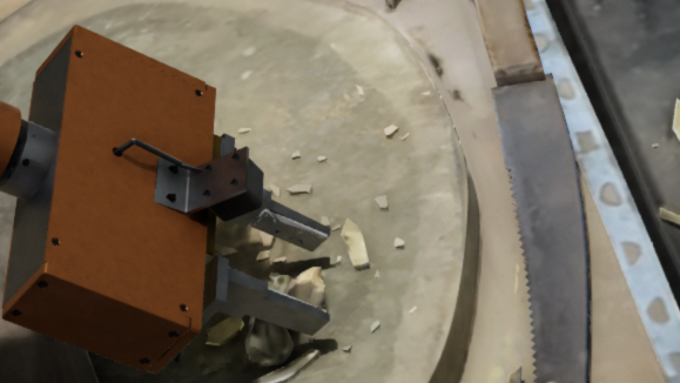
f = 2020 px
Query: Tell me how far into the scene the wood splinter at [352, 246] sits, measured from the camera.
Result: 106 cm
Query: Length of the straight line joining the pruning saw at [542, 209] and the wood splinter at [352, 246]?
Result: 10 cm
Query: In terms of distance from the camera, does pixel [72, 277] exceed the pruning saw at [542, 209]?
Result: no
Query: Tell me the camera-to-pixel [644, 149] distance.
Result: 112 cm
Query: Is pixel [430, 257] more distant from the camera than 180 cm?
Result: no
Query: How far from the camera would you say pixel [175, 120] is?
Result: 101 cm
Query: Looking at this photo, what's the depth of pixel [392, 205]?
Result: 108 cm
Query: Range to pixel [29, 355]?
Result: 107 cm
